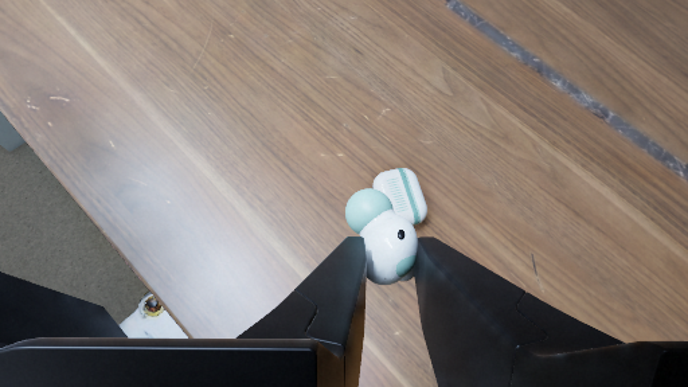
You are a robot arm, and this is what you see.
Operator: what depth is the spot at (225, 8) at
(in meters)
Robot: 0.559 m
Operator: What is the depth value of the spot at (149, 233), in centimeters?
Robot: 45.4 cm
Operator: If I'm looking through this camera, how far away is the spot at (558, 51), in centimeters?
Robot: 55.3 cm
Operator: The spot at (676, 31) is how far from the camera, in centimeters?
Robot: 57.1 cm
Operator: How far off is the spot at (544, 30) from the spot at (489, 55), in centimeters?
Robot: 8.1 cm
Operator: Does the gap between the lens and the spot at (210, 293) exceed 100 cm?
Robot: no
